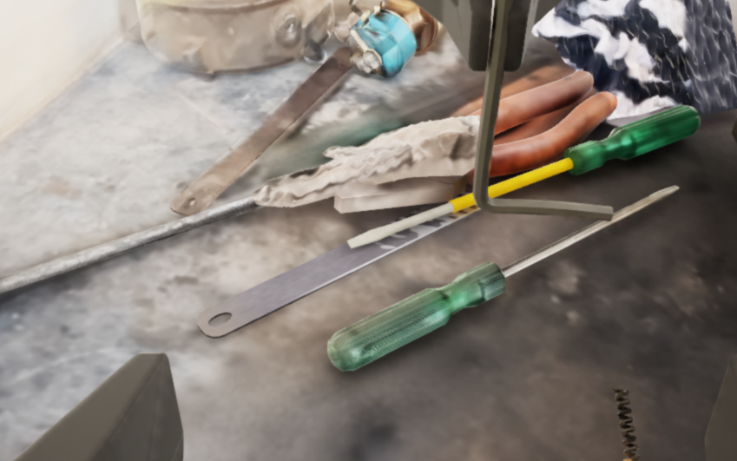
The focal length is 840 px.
Give me the range from the camera to the green screwdriver at 636,131. Answer in cm.
52.0 centimetres

Give me the range from the camera to pixel 343,148. Answer in cm.
52.9 centimetres

Give me the range from the camera to the long screwdriver at 373,332. Answer in cm.
39.8 centimetres

